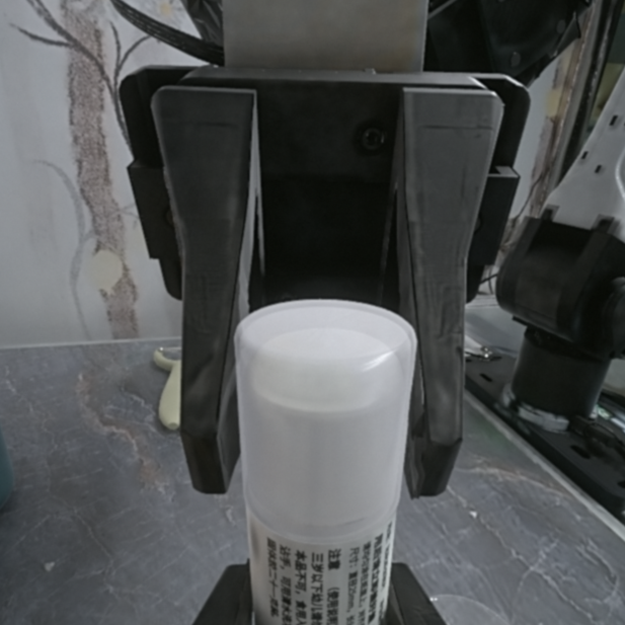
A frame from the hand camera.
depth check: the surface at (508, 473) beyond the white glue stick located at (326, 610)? Yes
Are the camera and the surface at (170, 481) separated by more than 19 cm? Yes
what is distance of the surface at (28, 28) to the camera 45.1 cm
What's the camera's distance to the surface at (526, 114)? 11.8 cm
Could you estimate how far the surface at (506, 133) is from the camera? 12.0 cm
